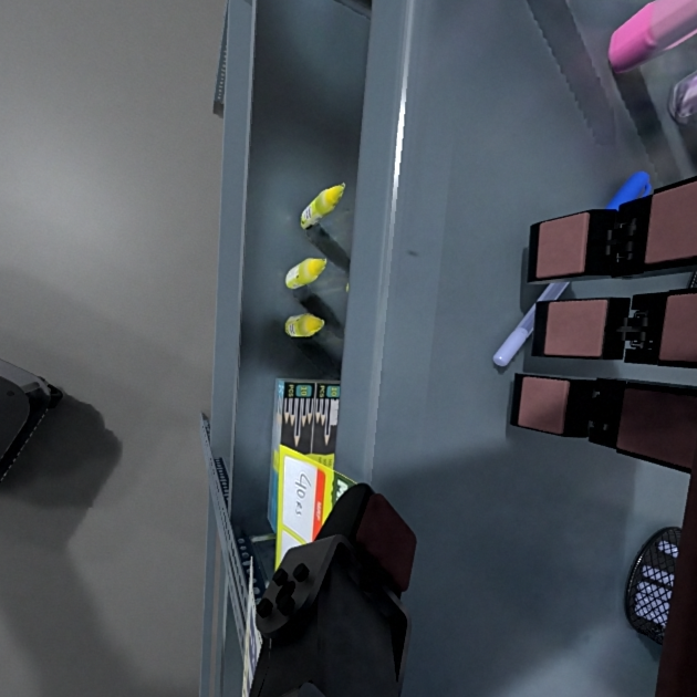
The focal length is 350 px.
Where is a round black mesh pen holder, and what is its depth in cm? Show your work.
Pixel: (645, 552)
Opposite edges: (640, 633), (657, 531)
Size in pixels = √((657 − 640)² + (633 − 531)²) = 103 px
Real size ≈ 7.2 cm
Depth = focal length × real size ÷ size in pixels = 350 × 7.2 ÷ 103 = 24.5 cm
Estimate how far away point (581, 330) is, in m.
0.149
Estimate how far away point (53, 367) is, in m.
1.165
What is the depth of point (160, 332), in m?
1.273
